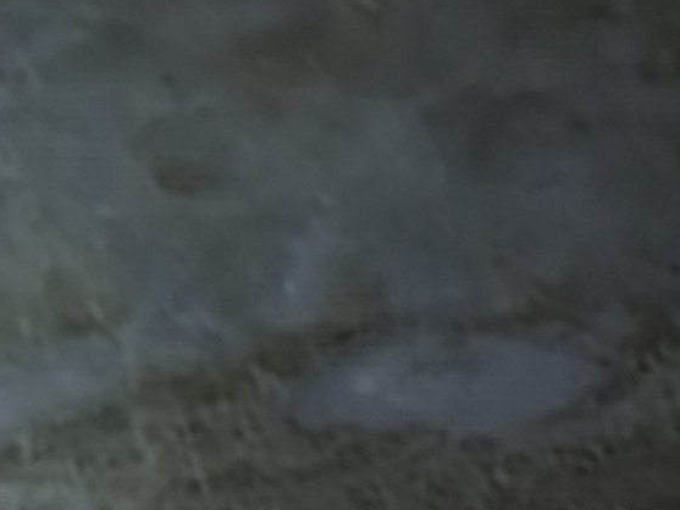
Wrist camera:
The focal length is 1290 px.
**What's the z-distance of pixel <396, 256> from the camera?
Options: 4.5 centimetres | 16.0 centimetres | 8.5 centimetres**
16.0 centimetres

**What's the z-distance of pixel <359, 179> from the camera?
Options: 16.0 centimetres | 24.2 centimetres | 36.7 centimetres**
16.0 centimetres

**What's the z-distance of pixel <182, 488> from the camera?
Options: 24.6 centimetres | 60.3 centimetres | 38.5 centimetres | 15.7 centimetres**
15.7 centimetres

